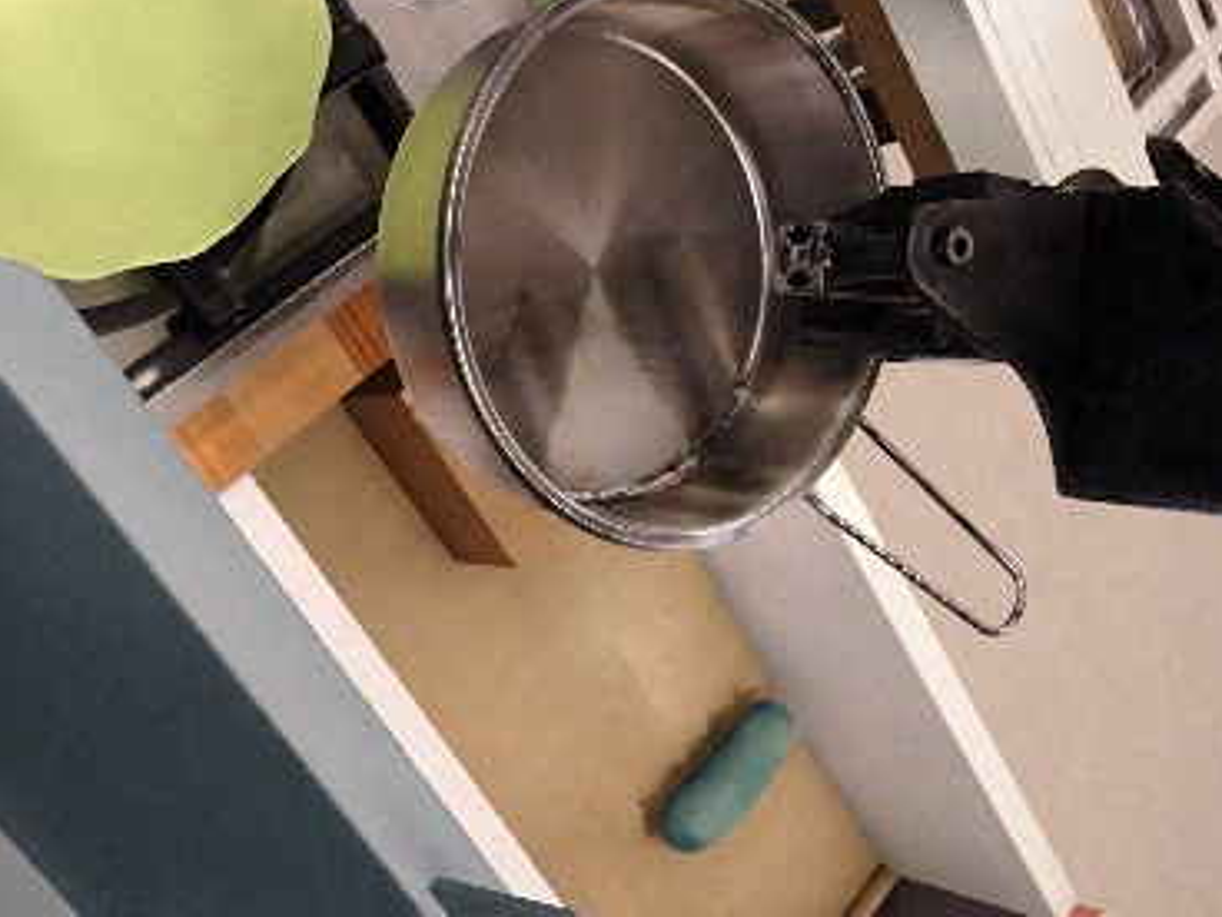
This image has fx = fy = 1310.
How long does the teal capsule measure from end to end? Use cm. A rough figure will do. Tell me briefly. Approximately 7 cm.
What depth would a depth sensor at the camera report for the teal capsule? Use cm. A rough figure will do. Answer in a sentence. It's about 48 cm away.
